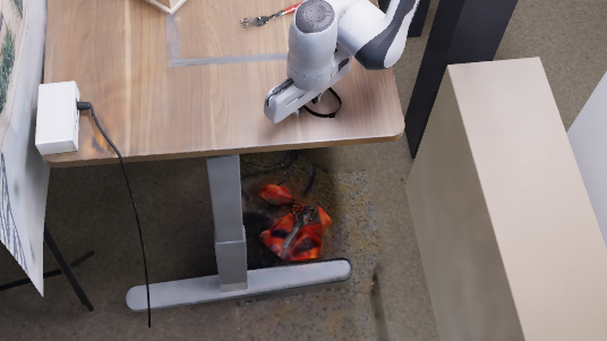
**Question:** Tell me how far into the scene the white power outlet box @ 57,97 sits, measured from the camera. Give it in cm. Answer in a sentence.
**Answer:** Its depth is about 154cm.

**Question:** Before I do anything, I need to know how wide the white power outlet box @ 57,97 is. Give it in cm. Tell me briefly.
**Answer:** 8cm or so.

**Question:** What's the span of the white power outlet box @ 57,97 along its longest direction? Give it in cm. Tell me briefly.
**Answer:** About 15cm.

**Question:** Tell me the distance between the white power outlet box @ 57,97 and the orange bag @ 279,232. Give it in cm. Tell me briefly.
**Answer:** Straight line: 99cm.

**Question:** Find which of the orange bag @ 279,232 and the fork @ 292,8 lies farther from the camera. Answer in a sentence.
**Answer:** The orange bag is further.

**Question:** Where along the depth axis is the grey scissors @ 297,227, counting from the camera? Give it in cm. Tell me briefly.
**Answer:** Roughly 237cm.

